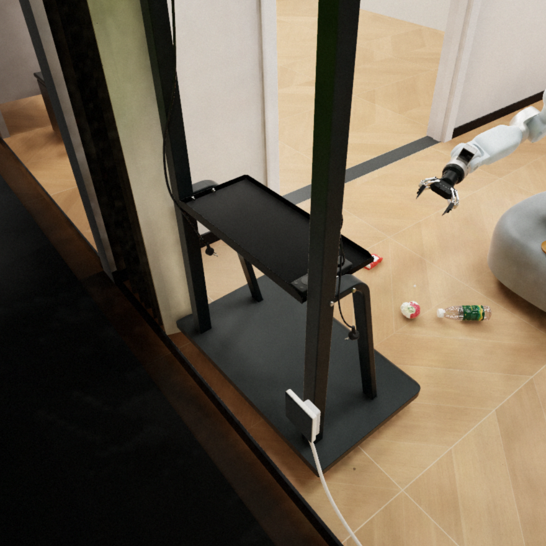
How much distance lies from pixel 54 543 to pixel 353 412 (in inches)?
32.00

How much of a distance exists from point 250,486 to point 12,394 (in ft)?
2.64

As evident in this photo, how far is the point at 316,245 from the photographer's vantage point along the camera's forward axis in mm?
919

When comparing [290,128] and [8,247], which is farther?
[290,128]

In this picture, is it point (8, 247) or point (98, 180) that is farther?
point (8, 247)

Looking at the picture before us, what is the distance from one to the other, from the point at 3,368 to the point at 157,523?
0.78 m

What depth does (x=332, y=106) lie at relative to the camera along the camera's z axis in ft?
2.44

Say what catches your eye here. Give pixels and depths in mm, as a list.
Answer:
- clear plastic bottle [473,309]: 1742 mm
- tv stand [263,327]: 1651 mm

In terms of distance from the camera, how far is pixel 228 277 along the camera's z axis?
6.538 feet

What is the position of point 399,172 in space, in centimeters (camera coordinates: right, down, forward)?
(64.8, -51.0, 259.8)

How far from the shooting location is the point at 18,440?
1457mm

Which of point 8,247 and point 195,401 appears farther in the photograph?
point 8,247

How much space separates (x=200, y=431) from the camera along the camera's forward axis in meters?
1.46

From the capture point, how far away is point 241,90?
1887 mm

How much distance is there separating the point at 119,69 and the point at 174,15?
23.8 centimetres

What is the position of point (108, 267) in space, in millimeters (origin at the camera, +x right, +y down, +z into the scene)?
(-618, -19, 1943)

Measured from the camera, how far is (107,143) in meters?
1.42

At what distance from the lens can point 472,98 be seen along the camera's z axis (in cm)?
282.3
